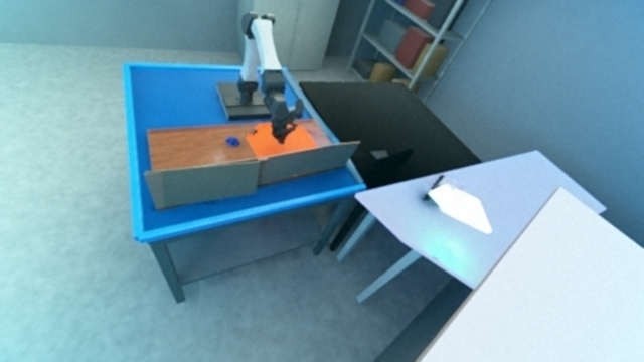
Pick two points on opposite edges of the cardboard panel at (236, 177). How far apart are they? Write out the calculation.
Real size ≈ 75.0 cm
Endpoints: (150, 190), (347, 161)
Size in the image = √((347 − 150)² + (190 − 161)²) = 199 px
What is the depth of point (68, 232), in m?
1.40
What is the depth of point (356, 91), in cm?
176.6
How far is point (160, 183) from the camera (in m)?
0.77
